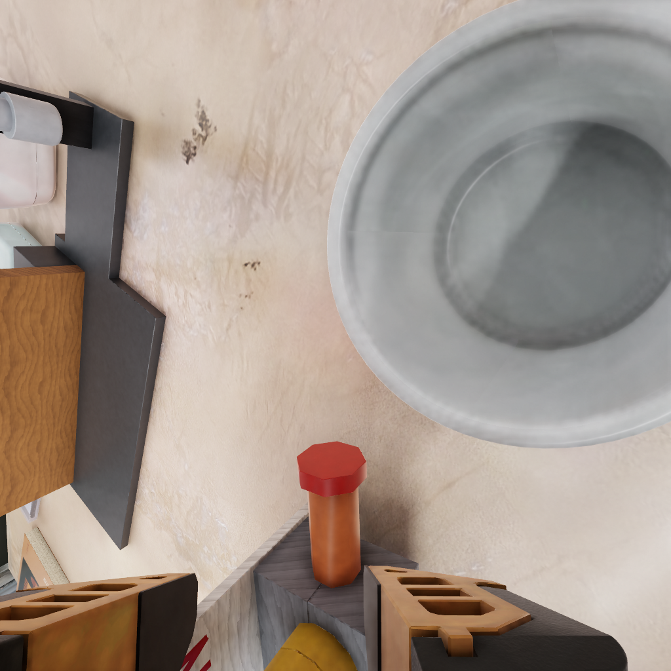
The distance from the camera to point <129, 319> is 0.26 metres.
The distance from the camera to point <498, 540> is 0.16 metres.
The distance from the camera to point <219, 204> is 0.20 metres.
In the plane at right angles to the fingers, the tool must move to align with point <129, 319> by 0.12 metres to the left and 0.09 metres up.
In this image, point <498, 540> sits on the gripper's right.
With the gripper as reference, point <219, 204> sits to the left.
